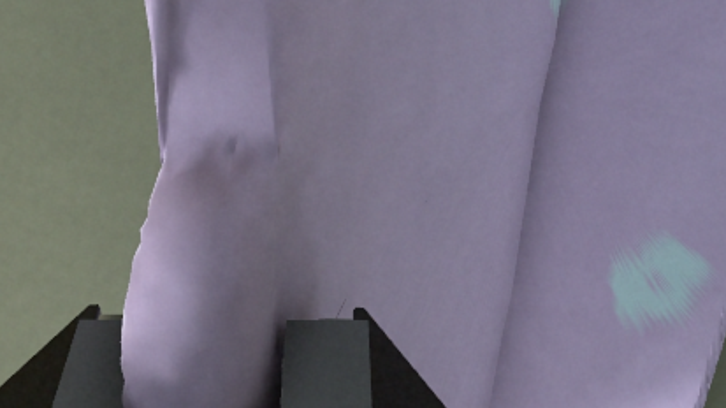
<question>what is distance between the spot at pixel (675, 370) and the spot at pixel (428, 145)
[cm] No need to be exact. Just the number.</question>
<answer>9</answer>
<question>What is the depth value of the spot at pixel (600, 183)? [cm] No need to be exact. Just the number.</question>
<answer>17</answer>
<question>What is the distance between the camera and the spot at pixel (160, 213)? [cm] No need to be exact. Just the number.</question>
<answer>7</answer>
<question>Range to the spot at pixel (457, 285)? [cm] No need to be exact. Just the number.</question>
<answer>15</answer>
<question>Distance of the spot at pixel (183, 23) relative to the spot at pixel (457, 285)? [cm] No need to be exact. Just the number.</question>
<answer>8</answer>
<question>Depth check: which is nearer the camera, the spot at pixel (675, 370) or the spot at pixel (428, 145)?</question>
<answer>spot at pixel (428, 145)</answer>
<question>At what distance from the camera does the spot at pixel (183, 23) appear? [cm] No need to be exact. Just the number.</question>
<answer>7</answer>
